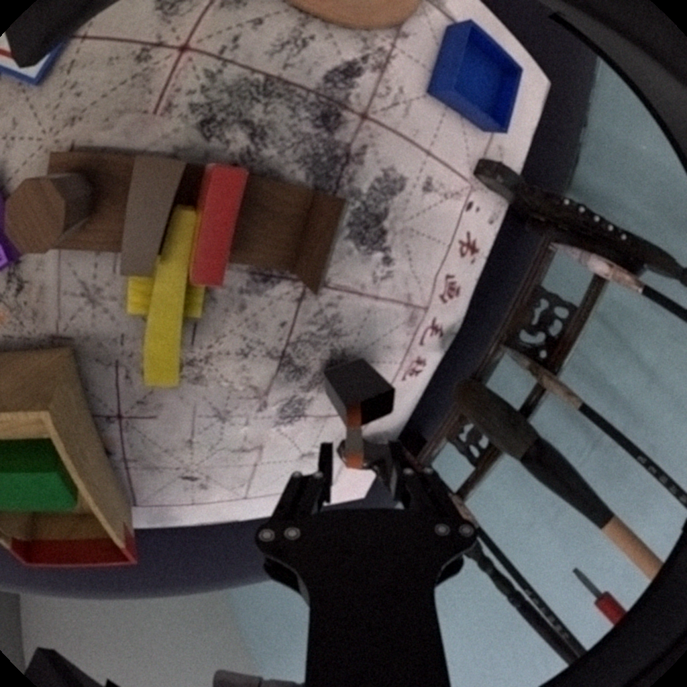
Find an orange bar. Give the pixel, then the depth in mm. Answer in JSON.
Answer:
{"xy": [354, 455], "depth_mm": 166}

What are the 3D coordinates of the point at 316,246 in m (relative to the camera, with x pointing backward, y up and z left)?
(-0.133, 0.042, 0.012)

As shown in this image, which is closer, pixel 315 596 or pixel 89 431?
pixel 315 596

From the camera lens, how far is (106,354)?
0.140 metres

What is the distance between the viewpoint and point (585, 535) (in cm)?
22.6

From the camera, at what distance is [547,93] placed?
182 millimetres

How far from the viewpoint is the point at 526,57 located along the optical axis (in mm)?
152

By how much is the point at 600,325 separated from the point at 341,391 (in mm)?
272

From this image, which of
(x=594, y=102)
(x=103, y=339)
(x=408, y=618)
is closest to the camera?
(x=408, y=618)

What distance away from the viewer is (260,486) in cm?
25.8

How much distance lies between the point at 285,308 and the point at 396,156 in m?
0.112

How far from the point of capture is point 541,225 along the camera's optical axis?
7.62 inches

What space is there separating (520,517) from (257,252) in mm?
387

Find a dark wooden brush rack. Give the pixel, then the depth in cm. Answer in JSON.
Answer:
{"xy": [559, 227], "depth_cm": 18.1}

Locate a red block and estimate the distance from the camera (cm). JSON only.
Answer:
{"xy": [208, 268], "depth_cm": 10.0}

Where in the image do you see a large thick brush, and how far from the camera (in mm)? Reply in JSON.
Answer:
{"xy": [474, 394], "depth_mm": 202}

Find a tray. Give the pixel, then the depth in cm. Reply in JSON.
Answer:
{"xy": [485, 75], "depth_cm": 14.4}

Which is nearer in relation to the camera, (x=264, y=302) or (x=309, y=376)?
(x=264, y=302)

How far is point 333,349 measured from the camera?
0.709ft

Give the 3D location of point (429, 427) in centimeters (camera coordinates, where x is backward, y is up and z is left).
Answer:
(-35.0, -9.8, -9.9)

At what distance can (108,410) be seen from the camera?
15.5 centimetres

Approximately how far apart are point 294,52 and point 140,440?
0.245 meters
